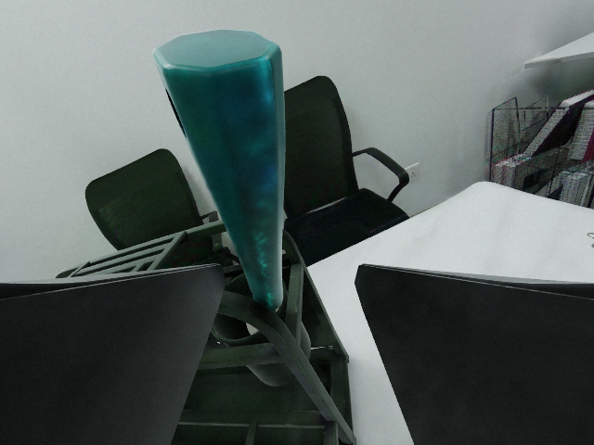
Question: Please tell me the depth of the teal handled utensil at pixel 219,90 as seen from the camera.
a) 0.04 m
b) 0.11 m
c) 0.06 m
d) 0.19 m
Answer: a

Question: How far from the camera would you say the point at 200,408 is?
a) 2.54 m
b) 1.28 m
c) 0.32 m
d) 0.64 m
Answer: c

Question: How far does the point at 219,258 lie from the point of view of this shot?
a) 0.80 m
b) 1.19 m
Answer: b

Question: Taking depth into account, what's the distance between the teal handled utensil at pixel 219,90 and the point at 351,273?
a) 0.11 m
b) 0.94 m
c) 0.46 m
d) 0.22 m
Answer: c

